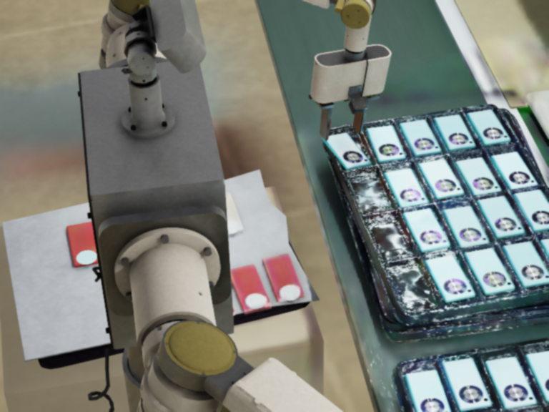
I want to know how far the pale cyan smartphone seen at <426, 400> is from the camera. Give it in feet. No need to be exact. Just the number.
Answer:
7
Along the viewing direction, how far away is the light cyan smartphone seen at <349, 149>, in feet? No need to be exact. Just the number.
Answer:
8
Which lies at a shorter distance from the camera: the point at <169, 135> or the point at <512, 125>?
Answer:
point at <169, 135>
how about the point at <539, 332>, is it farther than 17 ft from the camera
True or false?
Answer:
False.
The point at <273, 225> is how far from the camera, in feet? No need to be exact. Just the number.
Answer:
9
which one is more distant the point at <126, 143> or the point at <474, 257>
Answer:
point at <474, 257>
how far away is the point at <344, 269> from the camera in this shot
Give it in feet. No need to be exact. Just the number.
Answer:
8
